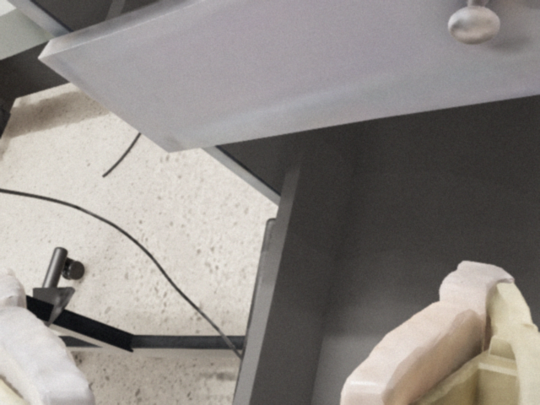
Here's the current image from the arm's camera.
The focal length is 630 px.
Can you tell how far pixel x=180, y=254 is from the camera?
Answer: Around 143.1 cm
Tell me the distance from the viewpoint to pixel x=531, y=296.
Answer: Around 53.7 cm
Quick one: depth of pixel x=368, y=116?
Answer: Around 43.7 cm
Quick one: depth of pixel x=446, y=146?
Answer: Around 65.2 cm
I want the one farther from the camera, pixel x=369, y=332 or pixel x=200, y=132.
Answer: Pixel x=369, y=332
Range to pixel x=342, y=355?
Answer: Around 61.7 cm
